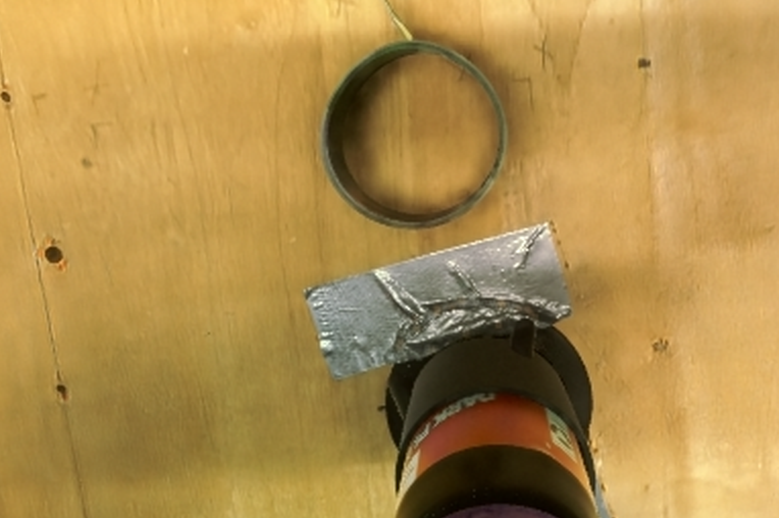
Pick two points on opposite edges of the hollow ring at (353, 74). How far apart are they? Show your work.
Physical size: about 8.1 cm
Edges: (377, 222), (451, 49)
Size in pixels = sqrt((451 - 377)^2 + (222 - 49)^2) = 188 px
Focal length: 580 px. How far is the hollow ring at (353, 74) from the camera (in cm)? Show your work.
Depth = focal length * physical size / size in pixels = 580 * 8.1 / 188 = 25.0 cm
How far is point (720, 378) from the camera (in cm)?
29.2
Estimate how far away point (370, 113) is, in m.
0.276
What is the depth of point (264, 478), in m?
0.300
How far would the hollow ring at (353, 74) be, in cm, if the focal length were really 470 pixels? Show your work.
Depth = focal length * physical size / size in pixels = 470 * 8.1 / 188 = 20.2 cm
